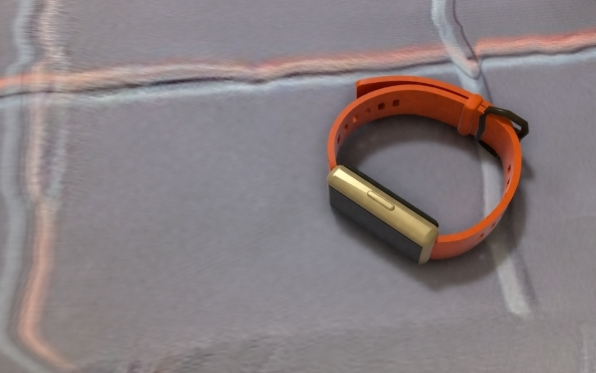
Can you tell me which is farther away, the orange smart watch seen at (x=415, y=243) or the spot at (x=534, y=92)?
The spot at (x=534, y=92).
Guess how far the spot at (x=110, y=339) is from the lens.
About 9.2 inches.
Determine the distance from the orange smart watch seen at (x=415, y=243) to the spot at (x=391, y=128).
About 2.3 inches.
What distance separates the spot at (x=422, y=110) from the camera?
About 10.2 inches.
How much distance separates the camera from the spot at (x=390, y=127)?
About 10.4 inches.
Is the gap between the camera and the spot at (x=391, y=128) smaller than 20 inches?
Yes.
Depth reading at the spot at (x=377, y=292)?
About 9.2 inches.
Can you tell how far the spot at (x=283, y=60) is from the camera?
About 11.1 inches.
